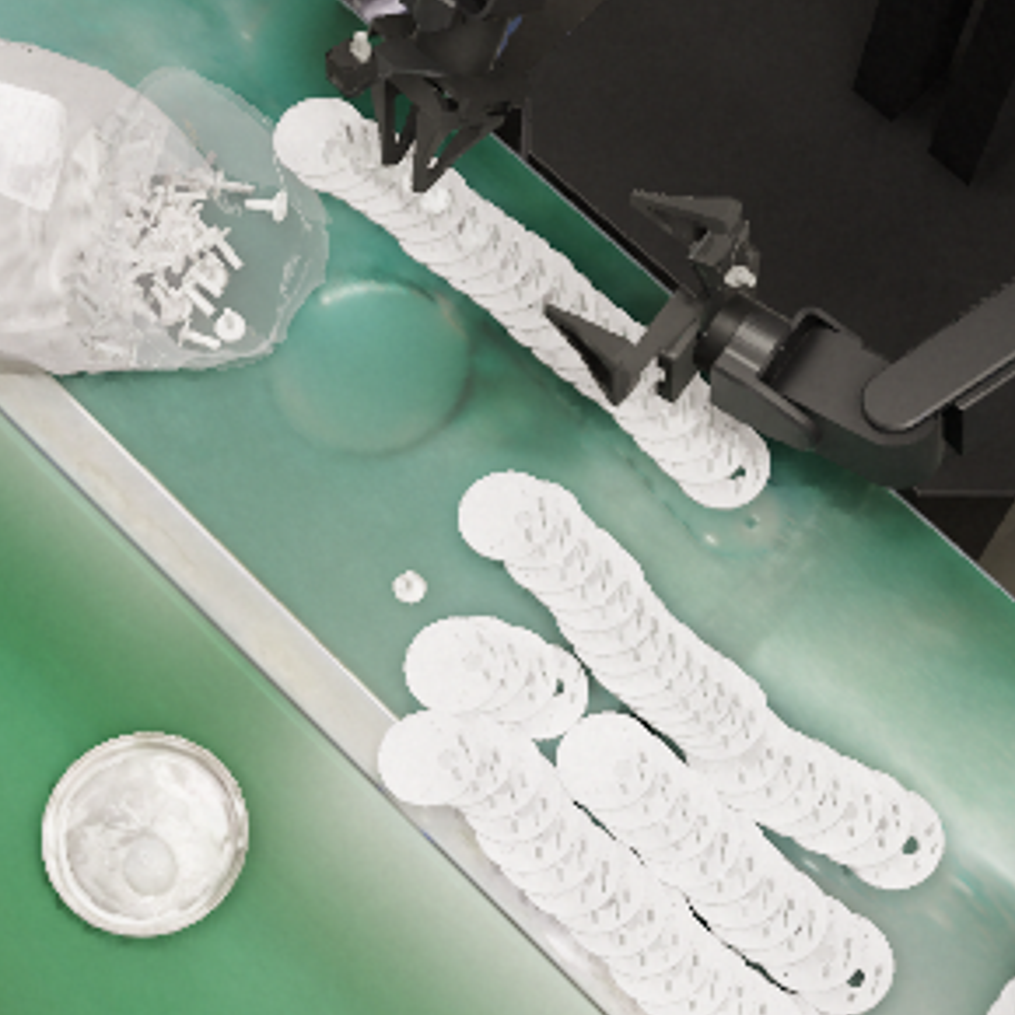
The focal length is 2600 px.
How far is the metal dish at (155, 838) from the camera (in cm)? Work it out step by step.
Physical size ≈ 13.2 cm
Edges: (99, 927), (191, 742)
Size in pixels = √((191 − 99)² + (927 − 742)²) = 207 px
Distance from the camera = focal length × physical size ÷ size in pixels = 2600 × 13.2 ÷ 207 = 165.8 cm
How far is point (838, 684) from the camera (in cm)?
170.6
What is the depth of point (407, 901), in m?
1.66
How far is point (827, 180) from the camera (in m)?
2.41
